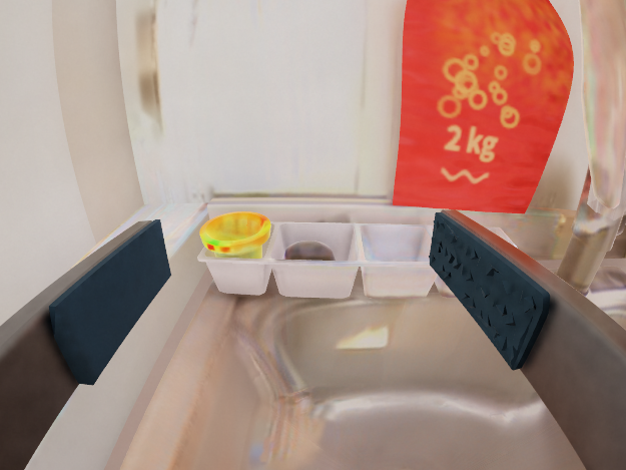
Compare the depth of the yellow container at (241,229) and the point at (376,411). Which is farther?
The point at (376,411).

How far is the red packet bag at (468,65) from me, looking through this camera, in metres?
Approx. 0.213 m.

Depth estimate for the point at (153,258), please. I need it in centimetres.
Approx. 8.3 cm.

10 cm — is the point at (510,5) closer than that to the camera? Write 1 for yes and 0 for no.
0

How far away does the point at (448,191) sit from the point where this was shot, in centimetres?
Approx. 28.9 cm.

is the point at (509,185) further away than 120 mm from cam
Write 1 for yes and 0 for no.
1

